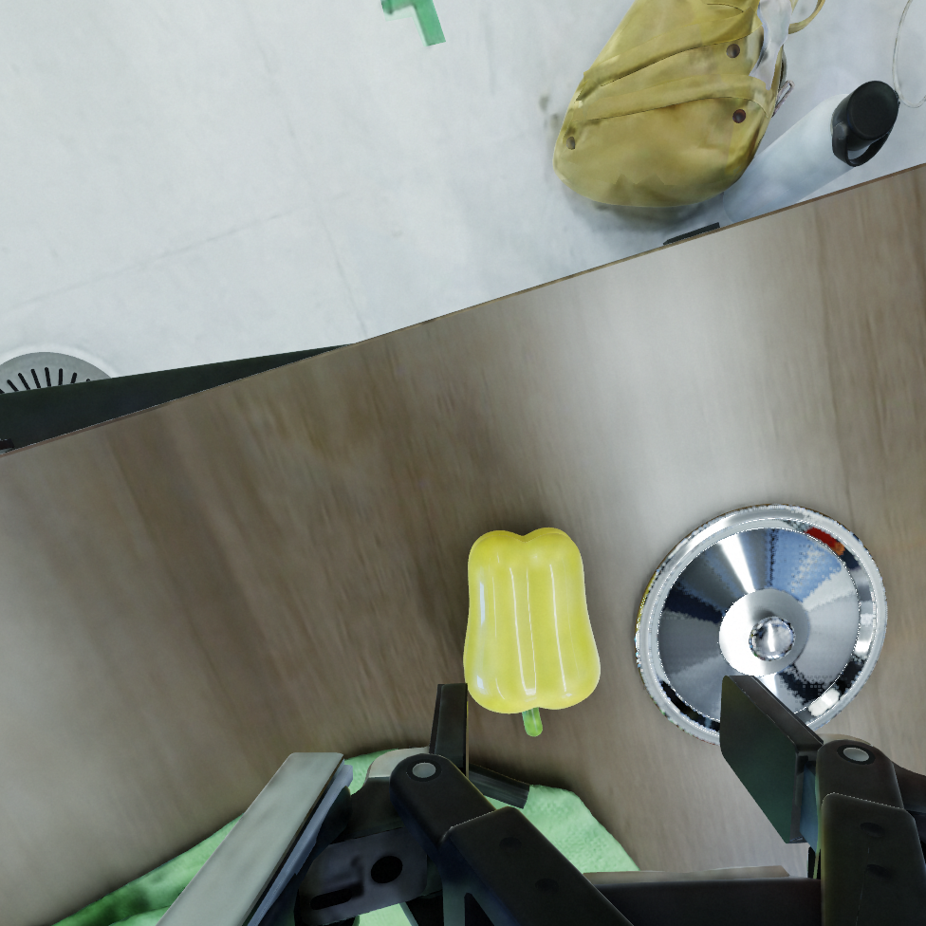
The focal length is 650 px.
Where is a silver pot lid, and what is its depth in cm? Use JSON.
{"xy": [747, 574], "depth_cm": 24.1}
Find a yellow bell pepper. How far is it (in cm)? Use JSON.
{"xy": [526, 610], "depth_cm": 20.1}
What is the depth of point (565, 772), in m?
0.258
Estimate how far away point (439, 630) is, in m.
0.241
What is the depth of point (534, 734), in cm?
22.6
